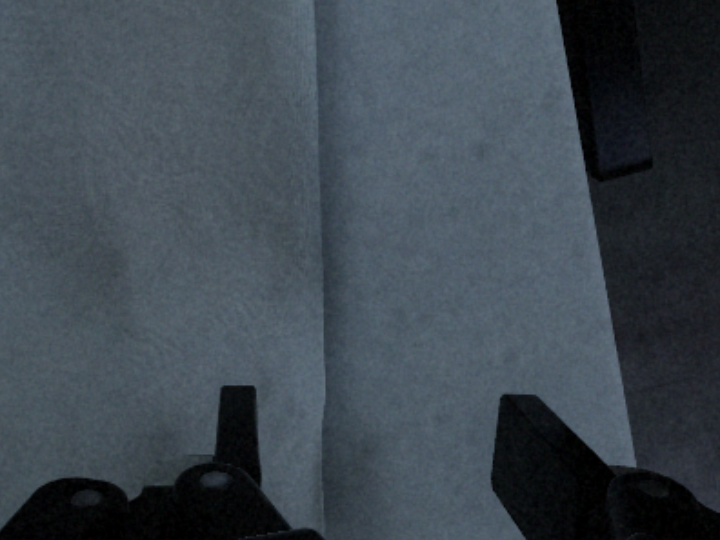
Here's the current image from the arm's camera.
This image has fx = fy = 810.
[request] What's the depth of the spot at [455, 433] in this frame in metres?
[reply] 0.228
[request] how far is the spot at [455, 433] from the spot at [470, 491] in real life
(in metres)
[reply] 0.018
[request] For the log: distance between the spot at [371, 517] and the spot at [490, 322] in metres?
[reply] 0.064
[request] Please report the distance between the lens and the spot at [470, 491]. (in metres)
[reply] 0.233
[request] I'd like the distance from the camera to the spot at [371, 517]. (in metres)
[reply] 0.230
[request] Of the spot at [30, 271] and the spot at [535, 384], which sits deeper in the scene?
[reply] spot at [535, 384]
[request] What's the depth to the spot at [490, 322] in metres?
[reply] 0.221
[request] Guess how far the spot at [539, 53] is from the lens. (in metres)
[reply] 0.206
